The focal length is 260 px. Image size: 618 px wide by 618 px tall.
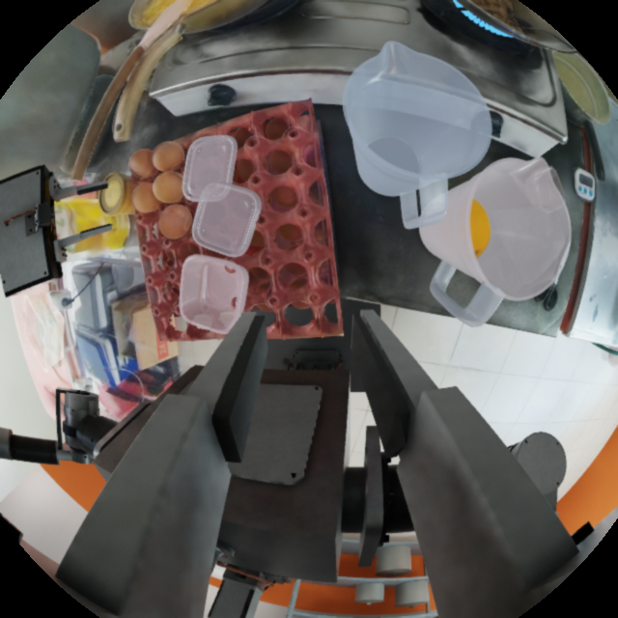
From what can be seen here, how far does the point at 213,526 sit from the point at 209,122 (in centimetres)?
55.5

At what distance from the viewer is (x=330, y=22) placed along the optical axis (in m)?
0.205

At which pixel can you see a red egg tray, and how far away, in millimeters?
(267, 221), 270 millimeters

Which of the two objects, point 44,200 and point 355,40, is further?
point 355,40

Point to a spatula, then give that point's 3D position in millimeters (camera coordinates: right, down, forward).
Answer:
(87, 154), at (-224, -157, 156)

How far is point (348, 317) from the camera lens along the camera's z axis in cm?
94.0

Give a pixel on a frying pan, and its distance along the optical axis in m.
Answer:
[120,122], 0.182 m

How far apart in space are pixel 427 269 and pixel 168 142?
0.433 meters

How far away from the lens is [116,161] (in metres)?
0.426

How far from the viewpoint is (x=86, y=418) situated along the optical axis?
33.5 cm

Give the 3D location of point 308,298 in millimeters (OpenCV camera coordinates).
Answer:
(-1, -11, 284)

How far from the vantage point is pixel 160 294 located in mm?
344

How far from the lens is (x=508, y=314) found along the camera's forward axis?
38.9 centimetres

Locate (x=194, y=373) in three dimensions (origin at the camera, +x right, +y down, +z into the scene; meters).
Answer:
(-0.209, 0.117, 0.429)

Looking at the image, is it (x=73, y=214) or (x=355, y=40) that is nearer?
(x=355, y=40)

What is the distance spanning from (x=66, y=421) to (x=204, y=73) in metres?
0.682

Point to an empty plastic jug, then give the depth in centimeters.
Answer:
[397,114], 26.2 centimeters

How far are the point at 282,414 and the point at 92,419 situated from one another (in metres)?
0.382

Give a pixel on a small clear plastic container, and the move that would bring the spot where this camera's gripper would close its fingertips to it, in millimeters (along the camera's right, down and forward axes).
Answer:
(201, 298), offset (-135, -20, 222)

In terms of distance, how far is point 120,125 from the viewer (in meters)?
0.184

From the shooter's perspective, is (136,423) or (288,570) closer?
(288,570)

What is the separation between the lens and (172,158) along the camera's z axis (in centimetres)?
25.4

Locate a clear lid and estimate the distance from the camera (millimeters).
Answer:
[216,227], 279 millimeters
